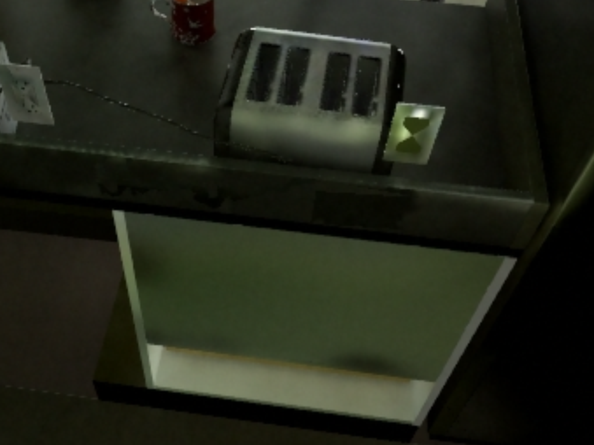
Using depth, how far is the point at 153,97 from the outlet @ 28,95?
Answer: 1.1 ft
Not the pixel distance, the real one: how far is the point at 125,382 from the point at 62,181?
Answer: 2.5 ft
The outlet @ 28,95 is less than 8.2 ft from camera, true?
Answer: Yes
